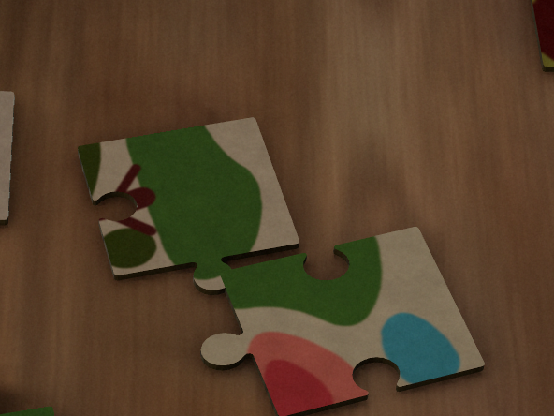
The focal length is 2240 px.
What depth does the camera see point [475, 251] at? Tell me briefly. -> Depth: 68.3 centimeters.
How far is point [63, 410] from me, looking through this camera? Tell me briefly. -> Approximately 63.8 centimeters.
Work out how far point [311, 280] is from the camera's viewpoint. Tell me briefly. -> Close to 66.8 centimeters.
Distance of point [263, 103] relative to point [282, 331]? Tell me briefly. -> Around 9.1 centimeters, point to point.
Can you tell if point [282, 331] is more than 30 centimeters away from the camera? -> yes
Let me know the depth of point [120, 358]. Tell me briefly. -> Roughly 65.0 centimeters from the viewpoint.
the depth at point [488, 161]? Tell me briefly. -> About 70.5 centimeters from the camera.
